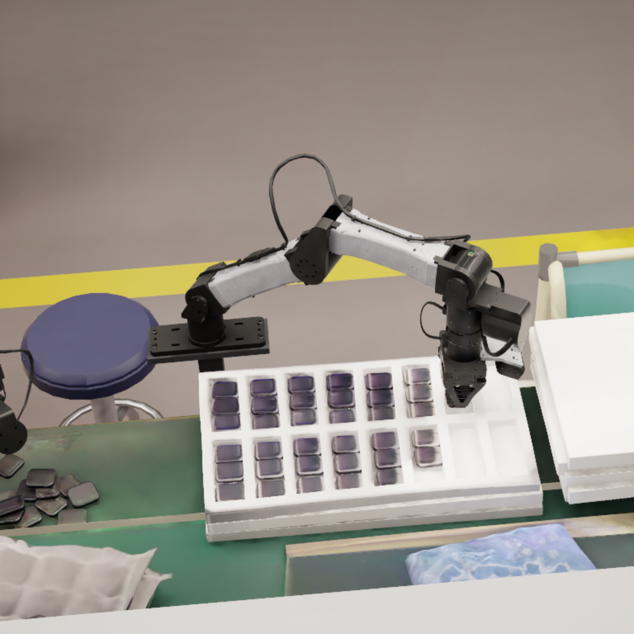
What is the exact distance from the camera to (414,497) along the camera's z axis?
2.522 metres

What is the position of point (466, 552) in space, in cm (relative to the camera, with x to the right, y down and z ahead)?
(22.0, 34.7, 244.0)

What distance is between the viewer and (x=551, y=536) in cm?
245.7

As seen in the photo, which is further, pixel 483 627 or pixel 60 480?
pixel 60 480

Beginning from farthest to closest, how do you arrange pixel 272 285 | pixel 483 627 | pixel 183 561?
pixel 272 285, pixel 183 561, pixel 483 627

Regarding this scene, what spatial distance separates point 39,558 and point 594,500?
0.829 m

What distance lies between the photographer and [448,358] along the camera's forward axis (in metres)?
2.583

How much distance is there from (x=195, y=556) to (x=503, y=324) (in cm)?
58.5

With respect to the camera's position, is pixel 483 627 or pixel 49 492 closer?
pixel 483 627

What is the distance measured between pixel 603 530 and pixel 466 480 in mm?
217

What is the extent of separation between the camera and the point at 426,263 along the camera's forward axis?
247.9 cm

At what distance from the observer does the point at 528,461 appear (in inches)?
100.51

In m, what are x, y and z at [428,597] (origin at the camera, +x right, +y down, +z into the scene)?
(0.075, 0.189, 1.118)

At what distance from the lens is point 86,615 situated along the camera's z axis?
3.686 ft

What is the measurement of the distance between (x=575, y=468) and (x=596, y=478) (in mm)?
40

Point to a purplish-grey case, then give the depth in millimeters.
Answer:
[343,442], 2609 millimeters

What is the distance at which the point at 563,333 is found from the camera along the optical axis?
8.686 feet

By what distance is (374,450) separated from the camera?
2.600 meters
